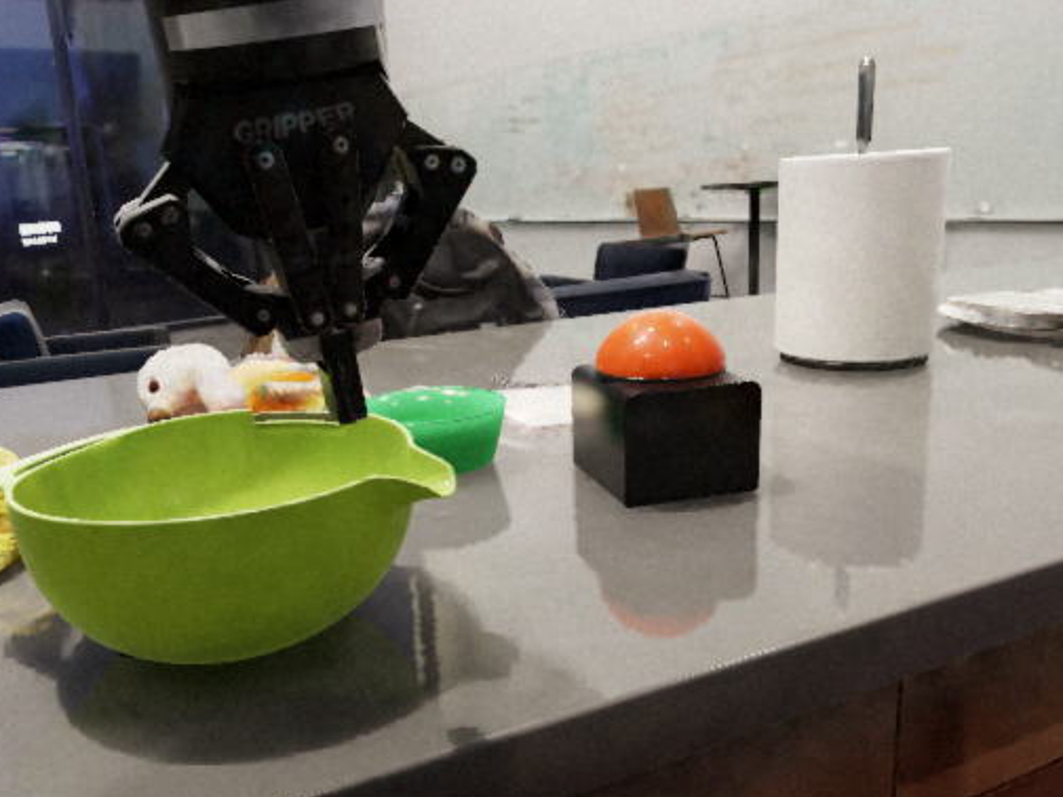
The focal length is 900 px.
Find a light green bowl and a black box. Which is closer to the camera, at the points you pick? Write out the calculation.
Light green bowl: at (148, 568), depth ≈ 35.1 cm
Black box: at (701, 433), depth ≈ 58.6 cm
Compare the depths: 35.1 < 58.6
Closer: light green bowl
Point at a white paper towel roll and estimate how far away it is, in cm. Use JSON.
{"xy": [834, 258], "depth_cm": 91.8}
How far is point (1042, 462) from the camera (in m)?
0.632
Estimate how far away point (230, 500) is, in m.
0.524
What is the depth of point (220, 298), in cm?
30.3
